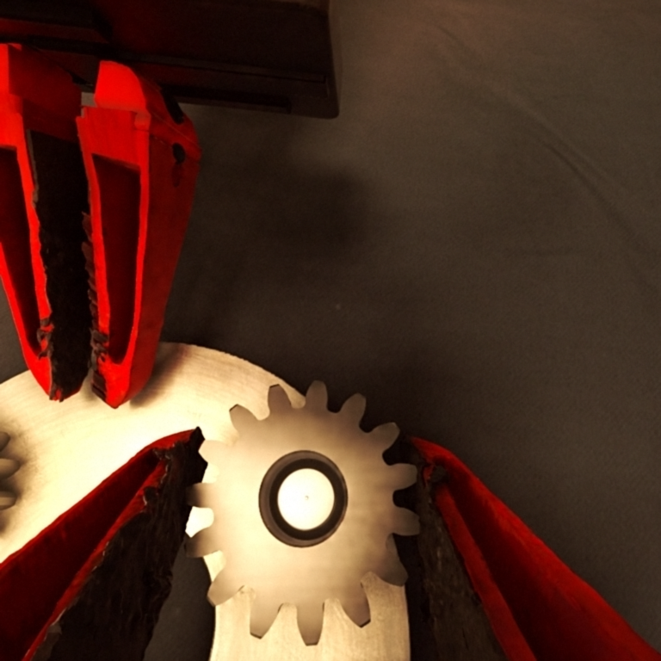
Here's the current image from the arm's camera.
**Camera distance of the point at x=640, y=323?**
Approx. 127 mm

**Measure how far the silver planetary gear at x=318, y=581 and the point at x=442, y=90 are from each other.**
Approx. 183 mm

**For the point at x=271, y=280 and the silver planetary gear at x=318, y=581, which is farther from the camera?**
The point at x=271, y=280

**What depth would a depth sensor at the camera report for the point at x=69, y=167?**
Approx. 88 mm

**For this image, is the camera closer to the point at x=522, y=0 or not, when compared with the point at x=442, y=90? True or false?**
False

**Is the point at x=318, y=647 nearer to the point the photo was taken from than the point at x=446, y=336? True or false?**
True

